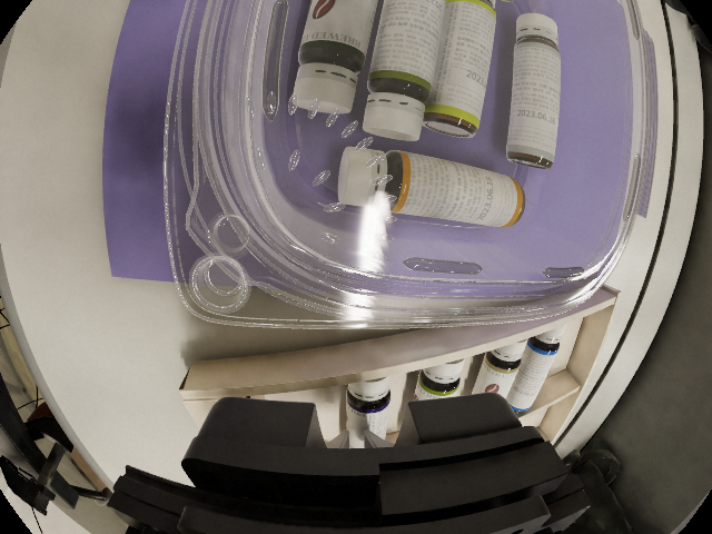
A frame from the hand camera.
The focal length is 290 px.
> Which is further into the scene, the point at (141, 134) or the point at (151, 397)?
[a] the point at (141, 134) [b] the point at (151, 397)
[b] the point at (151, 397)
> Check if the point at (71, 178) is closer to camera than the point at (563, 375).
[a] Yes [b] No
[a] Yes
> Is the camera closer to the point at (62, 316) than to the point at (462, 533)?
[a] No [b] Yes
[a] No
